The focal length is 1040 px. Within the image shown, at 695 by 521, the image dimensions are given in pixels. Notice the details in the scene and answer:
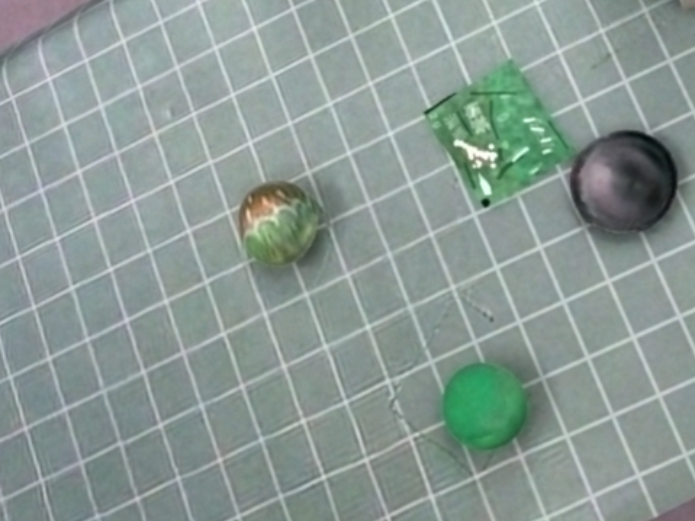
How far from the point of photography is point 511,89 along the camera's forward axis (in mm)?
845

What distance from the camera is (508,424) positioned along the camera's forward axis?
766 millimetres

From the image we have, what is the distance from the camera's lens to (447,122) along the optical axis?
863mm

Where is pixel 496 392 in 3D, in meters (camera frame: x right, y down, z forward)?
(0.110, 0.097, 0.765)

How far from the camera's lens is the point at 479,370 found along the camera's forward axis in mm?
779

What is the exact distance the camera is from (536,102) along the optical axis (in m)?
0.84

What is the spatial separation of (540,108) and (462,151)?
0.07 metres

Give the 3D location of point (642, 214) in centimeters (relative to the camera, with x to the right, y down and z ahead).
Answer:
(22.9, -3.5, 79.0)

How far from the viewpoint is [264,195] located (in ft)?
2.80

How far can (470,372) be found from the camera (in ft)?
2.56

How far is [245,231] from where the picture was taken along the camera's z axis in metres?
0.86

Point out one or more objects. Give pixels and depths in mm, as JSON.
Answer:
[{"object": "green packet", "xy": [495, 138], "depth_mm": 842}, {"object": "green ball", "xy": [479, 407], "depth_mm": 763}]
